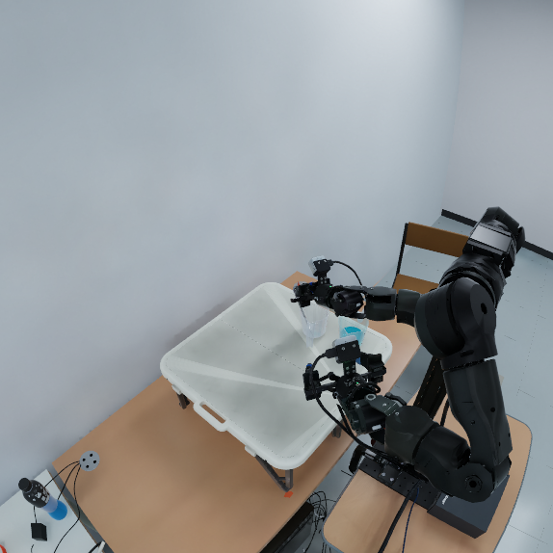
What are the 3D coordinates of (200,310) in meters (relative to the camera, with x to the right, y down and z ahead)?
(-0.293, 0.131, 1.379)

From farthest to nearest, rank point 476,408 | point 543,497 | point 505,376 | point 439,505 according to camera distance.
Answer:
point 505,376, point 543,497, point 439,505, point 476,408

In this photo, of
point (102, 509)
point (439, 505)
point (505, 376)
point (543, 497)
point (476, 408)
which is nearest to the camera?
point (476, 408)

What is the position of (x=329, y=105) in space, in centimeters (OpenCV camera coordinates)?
(23.8, -78.6, 153.1)

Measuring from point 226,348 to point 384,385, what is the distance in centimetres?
57.6

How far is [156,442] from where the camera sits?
105.9 cm

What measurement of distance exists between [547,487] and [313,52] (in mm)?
2483

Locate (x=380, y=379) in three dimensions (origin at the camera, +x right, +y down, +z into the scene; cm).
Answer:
(20.4, 19.9, 67.2)

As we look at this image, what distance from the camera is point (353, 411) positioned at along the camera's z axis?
549mm

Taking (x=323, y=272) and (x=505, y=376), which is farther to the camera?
(x=505, y=376)

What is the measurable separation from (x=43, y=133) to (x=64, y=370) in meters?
0.689

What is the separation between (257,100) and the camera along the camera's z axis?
1199 mm

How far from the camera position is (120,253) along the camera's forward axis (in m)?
1.008

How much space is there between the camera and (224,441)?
1.064m

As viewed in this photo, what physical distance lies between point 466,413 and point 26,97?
3.374ft

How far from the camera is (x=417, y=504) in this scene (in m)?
0.834

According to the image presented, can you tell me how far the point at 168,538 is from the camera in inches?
31.43

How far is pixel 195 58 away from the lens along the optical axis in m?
0.936

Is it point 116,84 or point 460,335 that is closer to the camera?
point 460,335

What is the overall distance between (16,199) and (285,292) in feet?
3.010

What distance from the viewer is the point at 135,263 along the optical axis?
106.2cm

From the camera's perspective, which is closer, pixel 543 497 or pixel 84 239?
pixel 84 239

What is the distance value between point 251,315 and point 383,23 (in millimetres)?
1723
